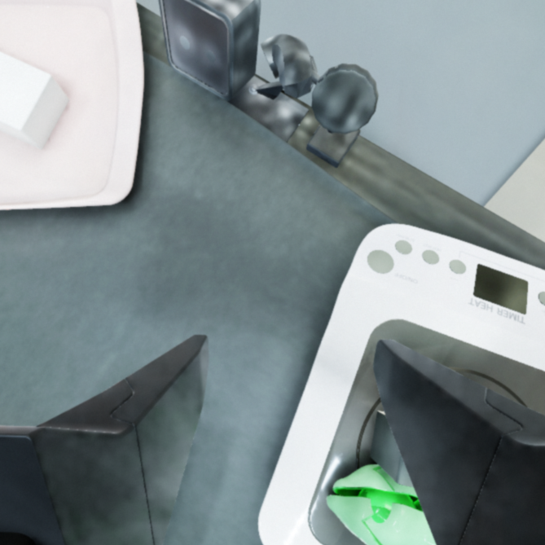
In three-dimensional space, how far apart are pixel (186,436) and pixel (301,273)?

They're about 0.146 metres apart.

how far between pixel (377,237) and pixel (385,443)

Just about 0.102 metres.

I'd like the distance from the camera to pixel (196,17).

The camera is 0.200 metres from pixel (196,17).

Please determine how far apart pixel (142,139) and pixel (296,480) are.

About 0.213 metres.

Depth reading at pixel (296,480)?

0.164 metres or so.

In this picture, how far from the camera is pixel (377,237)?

0.199 metres from the camera.

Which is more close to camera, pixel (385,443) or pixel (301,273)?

Pixel (385,443).

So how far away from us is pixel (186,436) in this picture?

0.085 metres or so.

